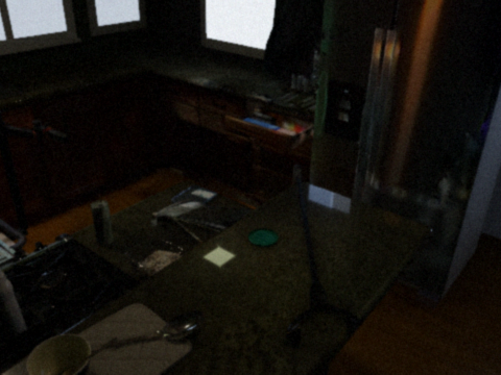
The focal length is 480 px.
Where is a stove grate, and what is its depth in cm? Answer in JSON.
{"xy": [64, 252], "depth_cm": 148.2}
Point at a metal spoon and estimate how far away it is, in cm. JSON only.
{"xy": [191, 320], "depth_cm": 105.4}
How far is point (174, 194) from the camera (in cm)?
193.4
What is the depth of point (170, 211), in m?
1.782
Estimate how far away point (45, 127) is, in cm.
157.9
